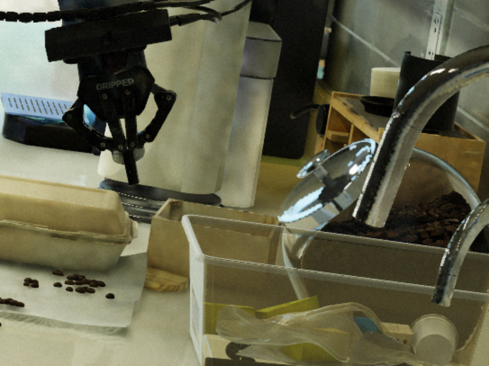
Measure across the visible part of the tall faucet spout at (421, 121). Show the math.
True size ≈ 16.2 cm
Endpoints: (354, 217), (472, 48)
Size in pixels = √((472 − 354)² + (217 − 48)²) = 206 px
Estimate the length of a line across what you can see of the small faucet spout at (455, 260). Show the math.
True size ≈ 9.8 cm
Endpoints: (435, 303), (484, 200)
Size in pixels = √((484 − 435)² + (303 − 200)²) = 114 px
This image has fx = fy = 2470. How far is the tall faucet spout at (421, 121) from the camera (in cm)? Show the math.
Depth = focal length × true size ÷ size in pixels = 2470 × 16.2 ÷ 206 = 194.2 cm
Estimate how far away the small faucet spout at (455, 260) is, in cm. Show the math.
Depth = focal length × true size ÷ size in pixels = 2470 × 9.8 ÷ 114 = 212.3 cm
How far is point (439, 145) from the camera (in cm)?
261.0
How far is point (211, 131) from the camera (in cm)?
293.7
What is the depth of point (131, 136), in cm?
264.4
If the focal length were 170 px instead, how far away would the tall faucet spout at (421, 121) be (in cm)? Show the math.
Depth = focal length × true size ÷ size in pixels = 170 × 16.2 ÷ 206 = 13.4 cm
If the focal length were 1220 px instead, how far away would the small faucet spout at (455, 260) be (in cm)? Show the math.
Depth = focal length × true size ÷ size in pixels = 1220 × 9.8 ÷ 114 = 104.9 cm
